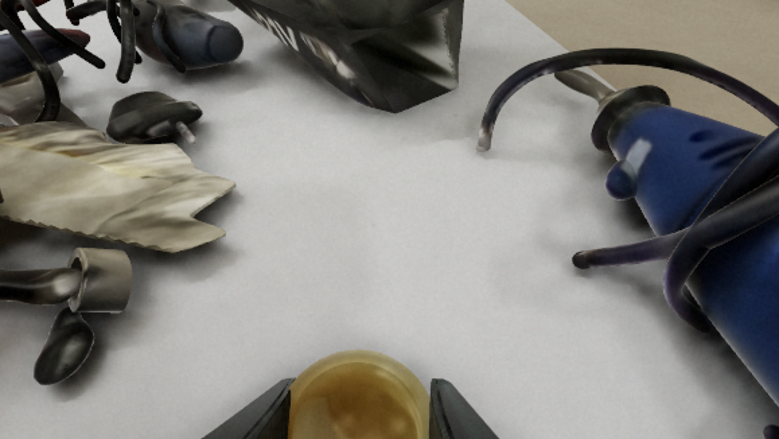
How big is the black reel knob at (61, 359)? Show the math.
Actual size ≈ 1.8 cm
Endpoints: (50, 384), (80, 316)
Size in the image = sqrt((80 - 50)^2 + (384 - 316)^2) = 74 px
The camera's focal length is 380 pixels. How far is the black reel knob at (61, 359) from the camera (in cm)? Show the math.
Depth = focal length * actual size / size in the image = 380 * 1.8 / 74 = 9.2 cm
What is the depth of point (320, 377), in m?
0.078
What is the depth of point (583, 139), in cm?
17.0
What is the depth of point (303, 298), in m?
0.113
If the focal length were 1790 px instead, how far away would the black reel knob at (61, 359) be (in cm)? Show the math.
Depth = focal length * actual size / size in the image = 1790 * 1.8 / 74 = 43.5 cm
